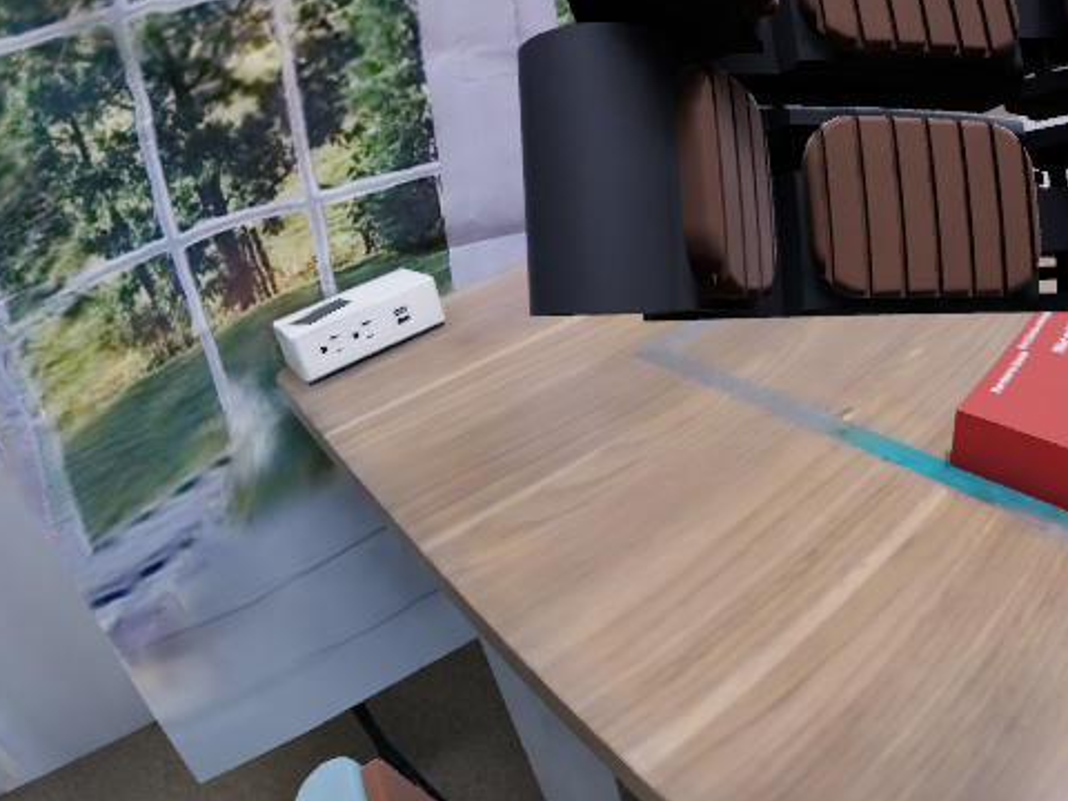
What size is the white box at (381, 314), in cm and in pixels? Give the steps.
Real size ≈ 14.7 cm
Endpoints: (285, 356), (437, 291)
Size in the image = sqrt((437 - 285)^2 + (356 - 291)^2) = 165 px
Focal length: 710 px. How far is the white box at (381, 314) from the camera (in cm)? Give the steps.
Distance from the camera = focal length * real size / size in the image = 710 * 14.7 / 165 = 63.3 cm
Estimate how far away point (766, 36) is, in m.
0.062
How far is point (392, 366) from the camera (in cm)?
58.4
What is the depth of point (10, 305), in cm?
47.5
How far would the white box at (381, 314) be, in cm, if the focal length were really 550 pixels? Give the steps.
Distance from the camera = focal length * real size / size in the image = 550 * 14.7 / 165 = 49.0 cm
